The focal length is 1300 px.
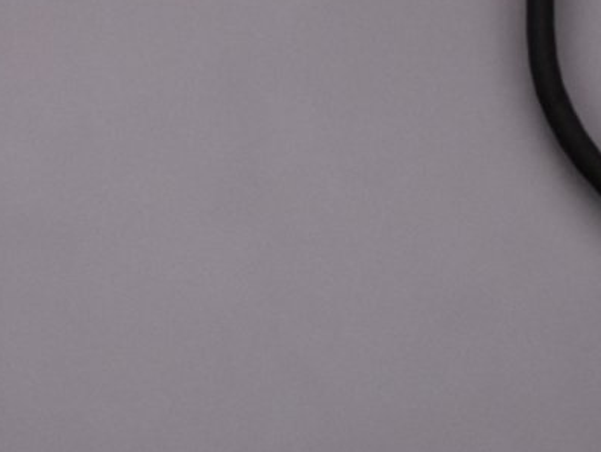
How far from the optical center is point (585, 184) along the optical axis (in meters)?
0.17

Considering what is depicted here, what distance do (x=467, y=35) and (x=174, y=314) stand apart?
0.175 ft

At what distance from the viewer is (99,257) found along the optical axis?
167 millimetres

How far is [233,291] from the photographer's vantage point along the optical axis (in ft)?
0.55

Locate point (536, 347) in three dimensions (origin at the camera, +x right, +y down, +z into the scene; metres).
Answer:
(0.030, 0.016, 0.168)

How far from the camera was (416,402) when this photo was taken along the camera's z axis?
16.6cm

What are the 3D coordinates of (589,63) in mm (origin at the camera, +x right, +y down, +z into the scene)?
(38, -21, 175)

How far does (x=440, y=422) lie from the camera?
166 mm

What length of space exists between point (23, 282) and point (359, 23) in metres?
0.06

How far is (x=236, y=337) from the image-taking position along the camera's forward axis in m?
0.17

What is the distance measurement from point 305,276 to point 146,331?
0.85 inches

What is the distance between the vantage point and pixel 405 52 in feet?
0.57

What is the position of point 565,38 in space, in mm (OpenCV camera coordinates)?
(35, -25, 175)

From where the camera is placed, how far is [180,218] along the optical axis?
16.8 centimetres

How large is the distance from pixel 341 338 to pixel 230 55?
40 mm

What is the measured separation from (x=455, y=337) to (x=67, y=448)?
0.168 ft

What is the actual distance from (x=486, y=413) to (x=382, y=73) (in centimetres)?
4.6

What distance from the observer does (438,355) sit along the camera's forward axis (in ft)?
0.55
